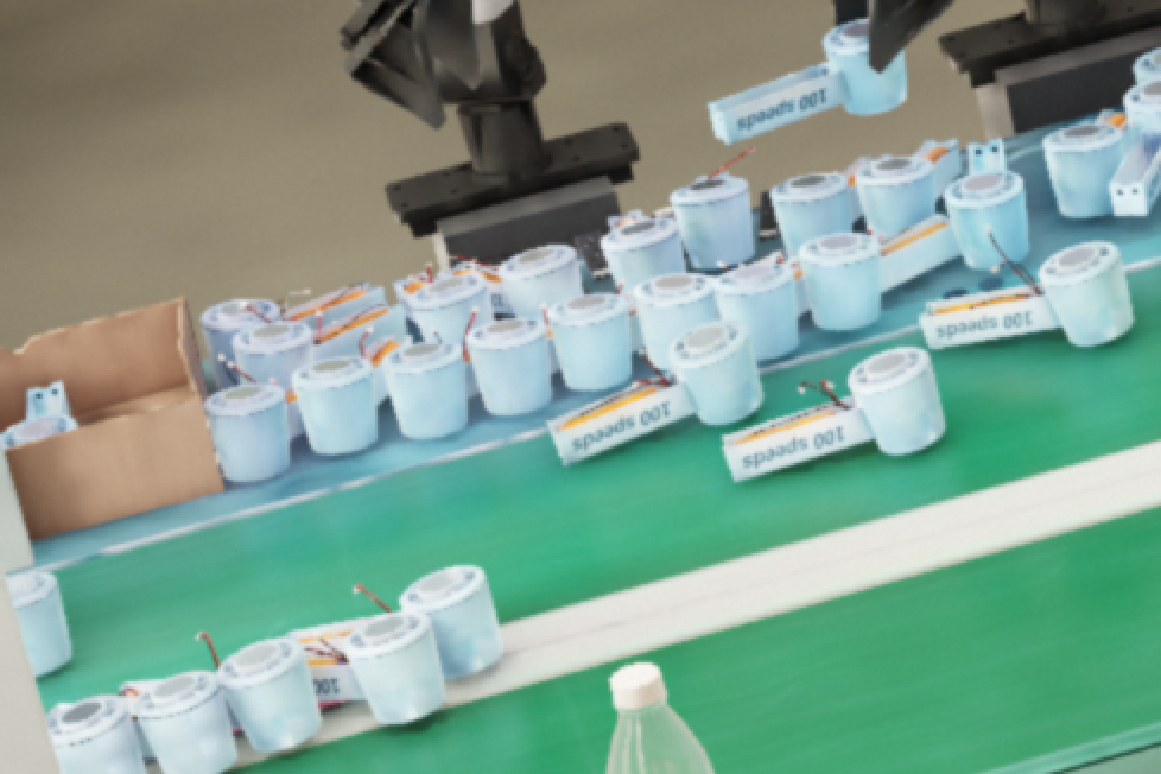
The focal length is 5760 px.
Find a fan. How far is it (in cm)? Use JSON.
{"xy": [720, 362], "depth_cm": 404.6}
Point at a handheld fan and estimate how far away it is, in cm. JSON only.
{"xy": [397, 651], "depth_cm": 371.3}
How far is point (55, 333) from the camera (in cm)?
428.4
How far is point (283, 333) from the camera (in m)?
4.22
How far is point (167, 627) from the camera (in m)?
3.96
